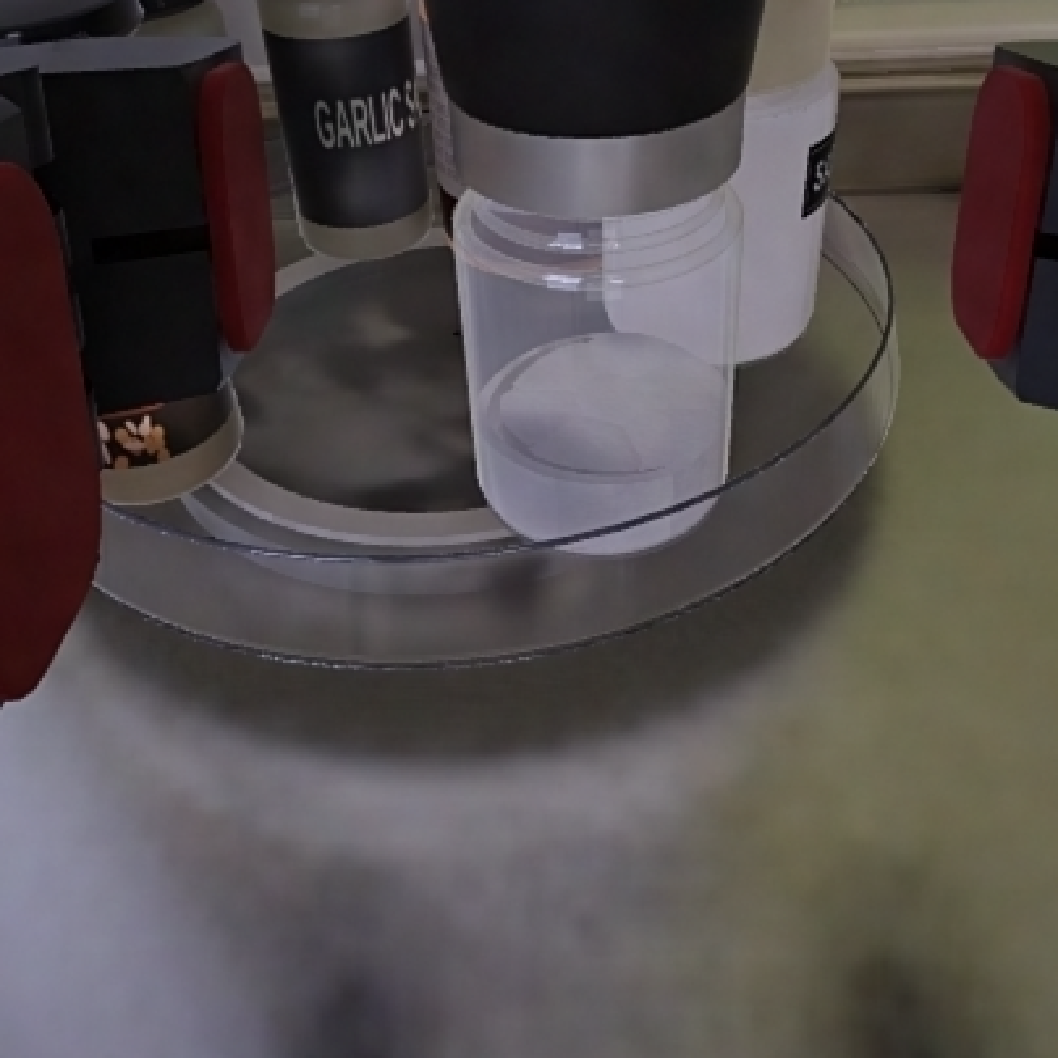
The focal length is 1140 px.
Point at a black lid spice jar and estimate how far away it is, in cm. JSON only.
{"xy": [354, 200], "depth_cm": 30.9}
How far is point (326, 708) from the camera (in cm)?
22.0
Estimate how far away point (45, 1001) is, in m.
0.176
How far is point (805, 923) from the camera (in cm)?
18.2
